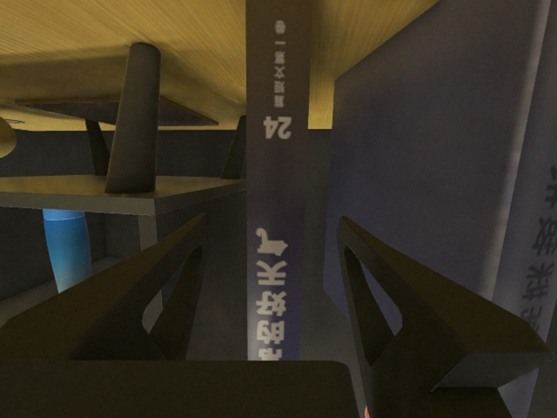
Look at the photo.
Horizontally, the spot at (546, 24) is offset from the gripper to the right.
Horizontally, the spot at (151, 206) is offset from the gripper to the left.
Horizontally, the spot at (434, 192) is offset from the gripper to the right.
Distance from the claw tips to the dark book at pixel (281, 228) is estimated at 2 cm.
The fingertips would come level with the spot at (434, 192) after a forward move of 2 cm.
